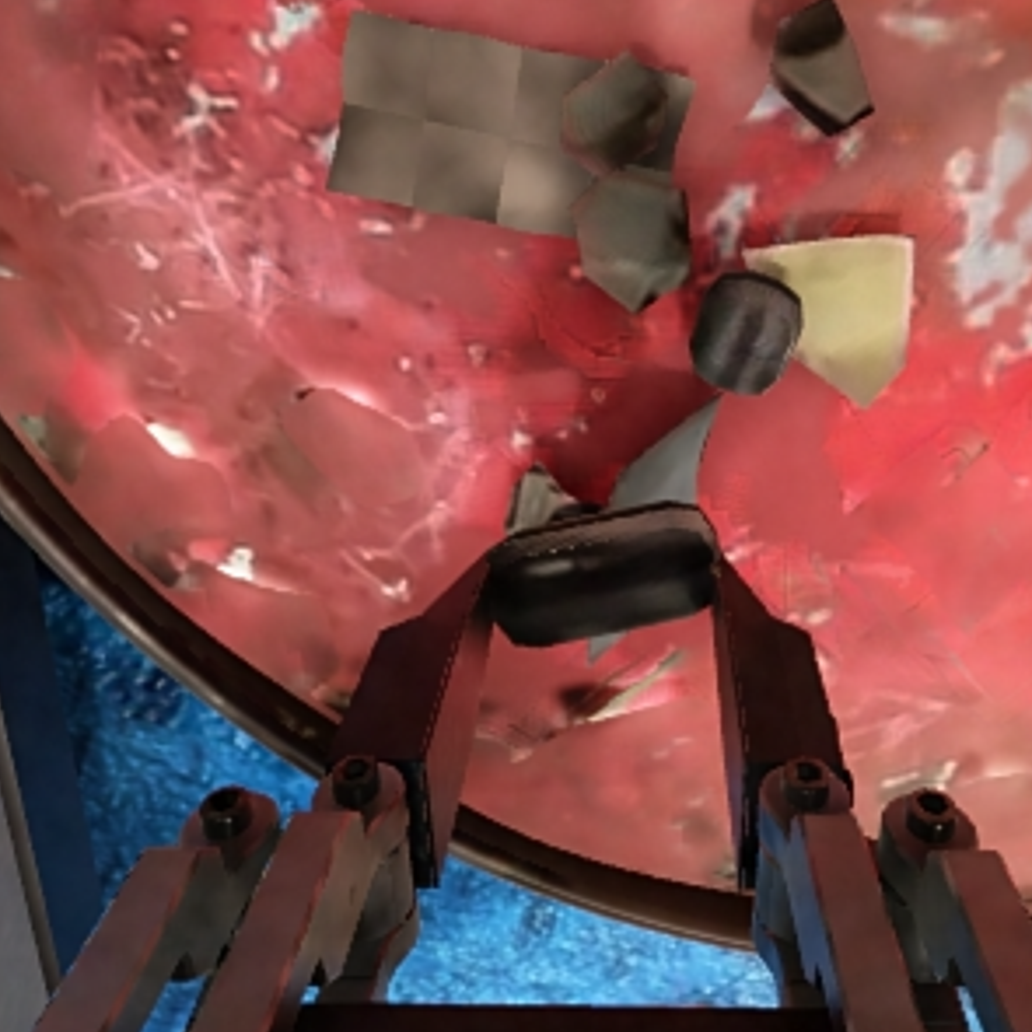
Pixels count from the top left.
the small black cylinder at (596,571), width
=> Approximately 21 mm.
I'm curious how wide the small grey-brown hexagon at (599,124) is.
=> I'd estimate 22 mm.
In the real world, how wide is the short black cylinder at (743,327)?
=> 20 mm or so.
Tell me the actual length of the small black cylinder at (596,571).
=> Somewhere around 39 mm.
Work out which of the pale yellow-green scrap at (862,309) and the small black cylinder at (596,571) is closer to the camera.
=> I'd say the small black cylinder.
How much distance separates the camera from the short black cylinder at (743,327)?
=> 190 mm or so.
